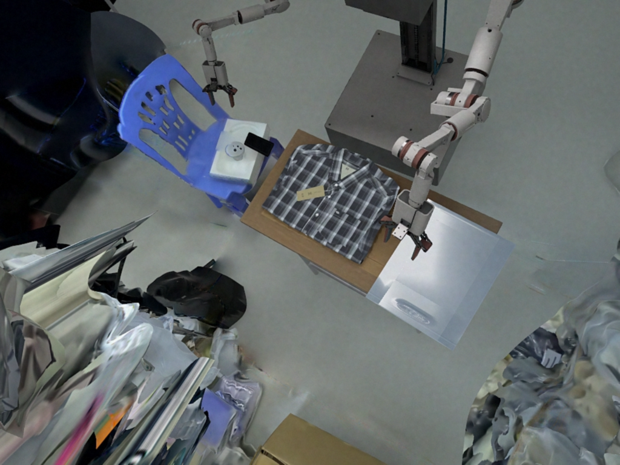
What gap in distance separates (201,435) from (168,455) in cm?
21.9

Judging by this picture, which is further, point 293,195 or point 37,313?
point 293,195

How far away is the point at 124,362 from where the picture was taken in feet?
4.30

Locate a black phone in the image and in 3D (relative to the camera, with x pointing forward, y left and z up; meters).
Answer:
(263,146), at (2.327, 0.208, 0.383)

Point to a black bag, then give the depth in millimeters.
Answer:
(221,292), 2398 millimeters

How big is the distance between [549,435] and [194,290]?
5.135 feet

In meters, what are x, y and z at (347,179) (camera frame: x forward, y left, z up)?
(1.858, -0.132, 0.188)

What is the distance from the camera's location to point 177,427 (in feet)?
4.83

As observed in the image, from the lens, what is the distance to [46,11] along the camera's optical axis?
221.2 centimetres

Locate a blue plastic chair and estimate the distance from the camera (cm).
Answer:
(206, 141), 249.6 cm

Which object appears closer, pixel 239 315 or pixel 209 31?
pixel 209 31

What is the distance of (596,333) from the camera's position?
2052mm

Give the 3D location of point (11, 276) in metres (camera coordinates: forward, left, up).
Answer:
(1.340, 0.761, -0.112)

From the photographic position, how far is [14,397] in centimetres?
110.2

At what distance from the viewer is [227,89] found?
2074mm

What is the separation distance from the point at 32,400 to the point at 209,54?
1338 millimetres

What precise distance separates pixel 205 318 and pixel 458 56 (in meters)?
1.63

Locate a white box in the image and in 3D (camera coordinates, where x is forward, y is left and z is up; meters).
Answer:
[230,126], at (2.404, 0.362, 0.484)

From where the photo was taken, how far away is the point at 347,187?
72.80 inches

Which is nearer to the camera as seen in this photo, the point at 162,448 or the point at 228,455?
the point at 162,448

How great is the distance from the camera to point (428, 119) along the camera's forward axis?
2305 millimetres
